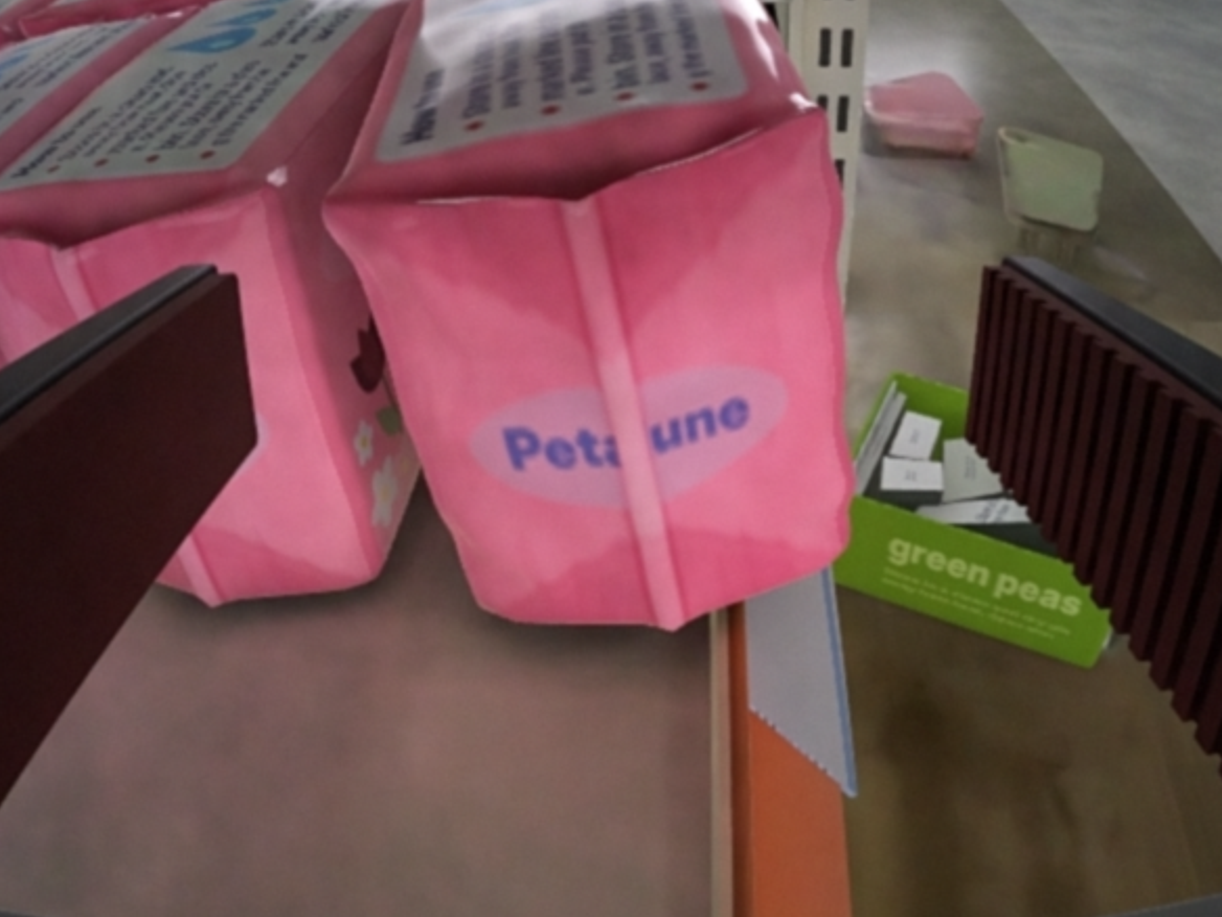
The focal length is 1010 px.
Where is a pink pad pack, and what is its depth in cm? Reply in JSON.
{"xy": [551, 210], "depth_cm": 13.6}
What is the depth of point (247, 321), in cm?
16.8
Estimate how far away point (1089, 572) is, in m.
0.084
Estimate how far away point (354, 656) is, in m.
0.203
